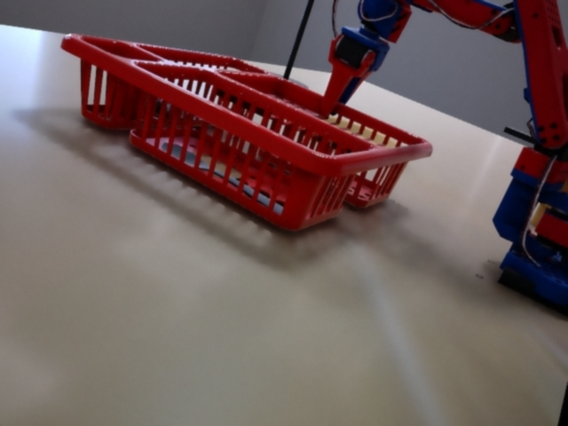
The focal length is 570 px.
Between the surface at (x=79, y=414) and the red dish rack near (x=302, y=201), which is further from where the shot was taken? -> the red dish rack near (x=302, y=201)
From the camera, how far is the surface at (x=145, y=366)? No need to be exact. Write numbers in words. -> ten inches
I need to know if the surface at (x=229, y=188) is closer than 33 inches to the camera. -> yep
